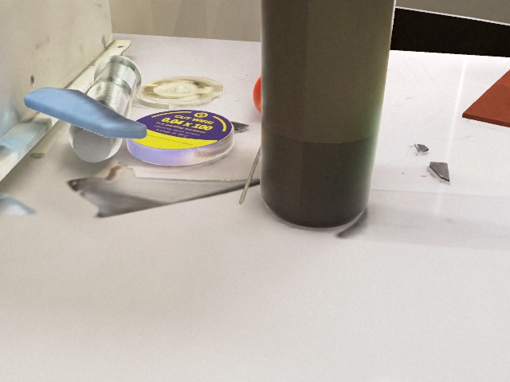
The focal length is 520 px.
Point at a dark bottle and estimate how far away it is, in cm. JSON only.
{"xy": [319, 112], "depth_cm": 15.9}
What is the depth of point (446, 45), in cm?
103.3
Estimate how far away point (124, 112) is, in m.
0.24
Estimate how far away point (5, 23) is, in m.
0.22
